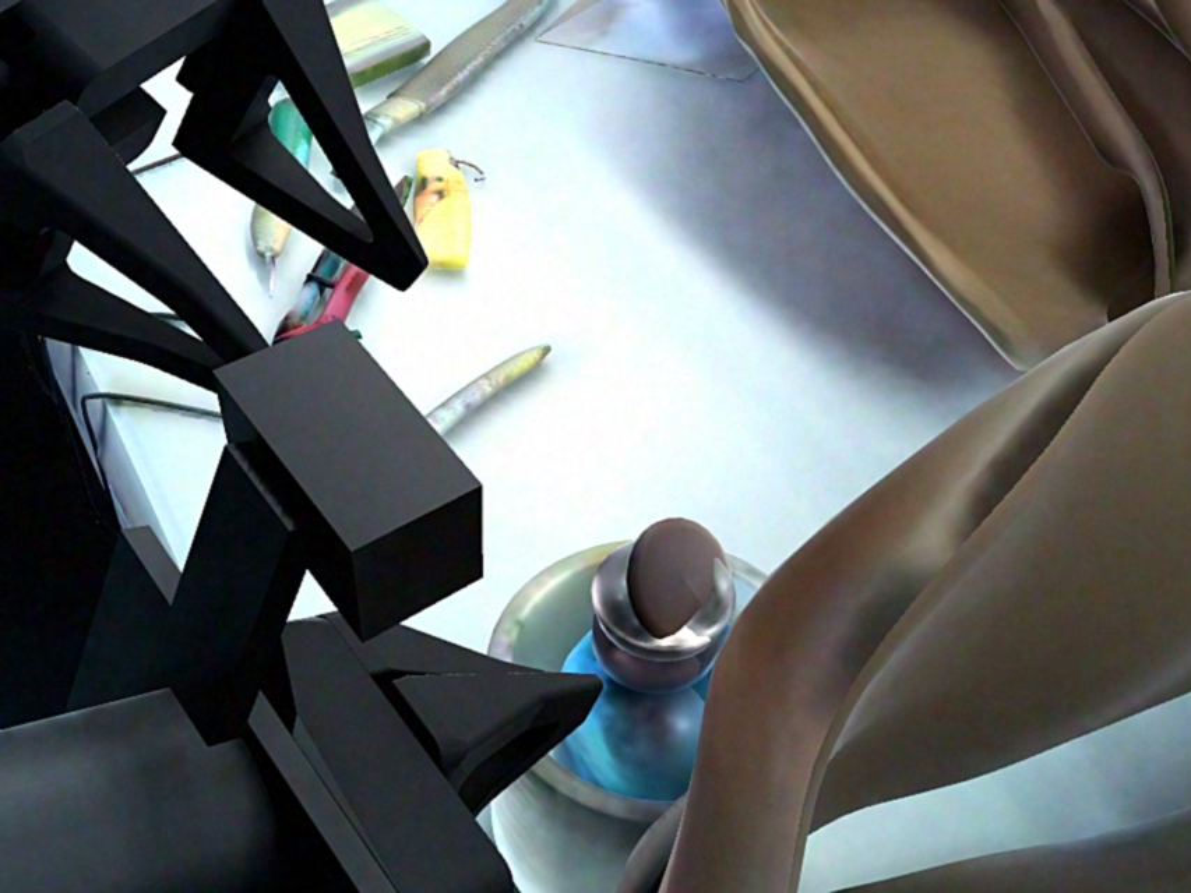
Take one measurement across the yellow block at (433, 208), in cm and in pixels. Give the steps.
Physical size ~ 2.4 cm
Endpoints: (413, 207), (470, 211)
Apparent size = sqrt((470 - 413)**2 + (211 - 207)**2) = 57 px
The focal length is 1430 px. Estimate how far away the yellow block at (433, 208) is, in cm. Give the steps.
Depth = focal length * physical size / apparent size = 1430 * 2.4 / 57 = 60.2 cm
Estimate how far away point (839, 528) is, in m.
0.248
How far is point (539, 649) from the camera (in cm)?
41.6
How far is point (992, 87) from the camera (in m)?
0.599
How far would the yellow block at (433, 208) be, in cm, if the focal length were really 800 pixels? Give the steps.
Depth = focal length * physical size / apparent size = 800 * 2.4 / 57 = 33.7 cm
